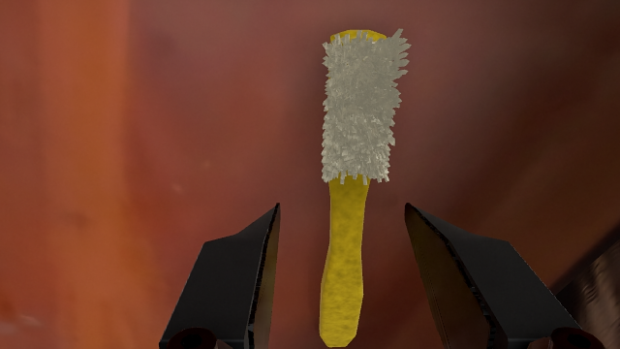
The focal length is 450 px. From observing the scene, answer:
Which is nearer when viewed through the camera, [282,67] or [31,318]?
[282,67]

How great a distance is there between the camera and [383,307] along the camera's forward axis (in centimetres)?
15.5

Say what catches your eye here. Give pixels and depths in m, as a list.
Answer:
- yellow handled brush (358,109): 0.091 m

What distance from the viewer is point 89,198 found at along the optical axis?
4.81 inches

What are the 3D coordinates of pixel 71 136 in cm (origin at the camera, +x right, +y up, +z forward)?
(-5.8, 0.9, 10.9)

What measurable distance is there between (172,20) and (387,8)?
4.3 cm

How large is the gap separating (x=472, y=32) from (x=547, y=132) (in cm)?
3.4

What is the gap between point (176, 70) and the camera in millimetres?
97

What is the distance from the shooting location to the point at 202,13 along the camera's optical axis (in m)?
0.09

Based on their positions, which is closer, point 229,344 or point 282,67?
point 229,344

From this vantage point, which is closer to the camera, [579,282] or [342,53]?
[342,53]

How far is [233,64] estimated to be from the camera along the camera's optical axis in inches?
3.80

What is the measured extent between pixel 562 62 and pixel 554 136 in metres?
0.02

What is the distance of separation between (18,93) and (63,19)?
0.076 ft

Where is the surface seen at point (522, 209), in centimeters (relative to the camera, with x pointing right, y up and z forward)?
(5.9, -1.0, 12.4)

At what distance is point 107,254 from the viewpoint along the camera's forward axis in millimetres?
138

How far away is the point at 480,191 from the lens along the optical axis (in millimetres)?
120

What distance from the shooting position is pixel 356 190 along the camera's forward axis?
4.40 inches
